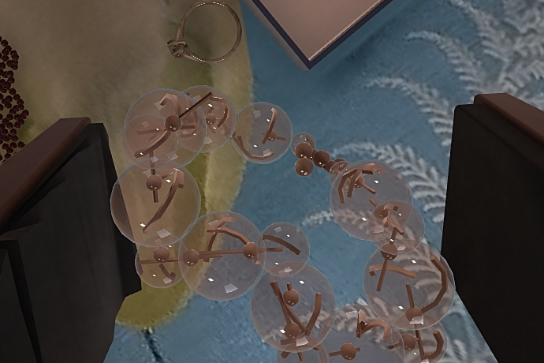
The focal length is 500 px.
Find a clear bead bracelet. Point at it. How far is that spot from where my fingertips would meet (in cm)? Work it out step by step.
Where the fingertips would meet: pixel (283, 196), depth ≈ 7.2 cm
Clear bead bracelet: pixel (215, 259), depth ≈ 6.4 cm
Ahead = object depth - fingertip depth = 6.4 - 7.2 = -0.8 cm
Right of the fingertips ≈ -0.9 cm
Down from the fingertips ≈ 0.7 cm
Distance = √(ahead² + right² + down²) = √((-0.8)² + (-0.9)² + 0.7²) = 1.4 cm
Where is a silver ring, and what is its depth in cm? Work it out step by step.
Position in the image: (177, 46)
Edges: (192, 59), (227, 4)
Span in pixels = √((227 - 192)² + (59 - 4)²) = 65 px
True span ≈ 2.1 cm
Depth = focal length × true span / span in pixels = 500 × 2.1 / 65 = 16.2 cm
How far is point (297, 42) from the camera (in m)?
0.167
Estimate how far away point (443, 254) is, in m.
0.074
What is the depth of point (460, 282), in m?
0.068
